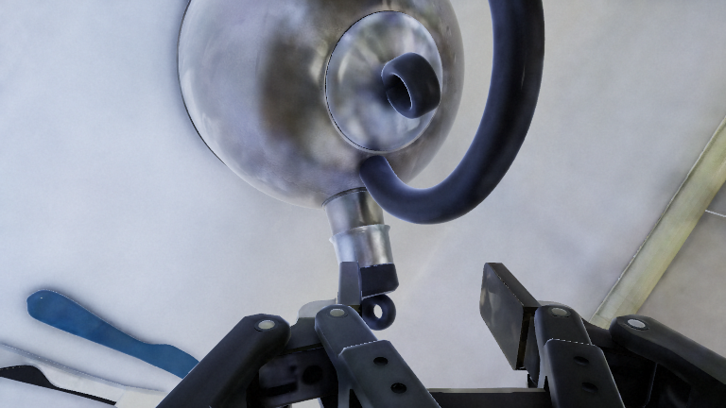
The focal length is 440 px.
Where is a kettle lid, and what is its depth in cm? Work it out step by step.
Pixel: (406, 65)
Opposite edges: (383, 10), (383, 150)
Span in pixels = 150 − 10 = 140 px
Actual span ≈ 7.5 cm
Depth = focal length × actual span ÷ span in pixels = 440 × 7.5 ÷ 140 = 23.6 cm
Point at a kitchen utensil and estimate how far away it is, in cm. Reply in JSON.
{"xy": [91, 389], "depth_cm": 34.8}
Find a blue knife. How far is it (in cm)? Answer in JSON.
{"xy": [60, 314], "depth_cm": 32.0}
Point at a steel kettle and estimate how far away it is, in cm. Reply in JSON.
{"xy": [249, 112], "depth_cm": 24.2}
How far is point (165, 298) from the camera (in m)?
0.36
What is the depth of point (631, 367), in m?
0.12
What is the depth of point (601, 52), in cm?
45.7
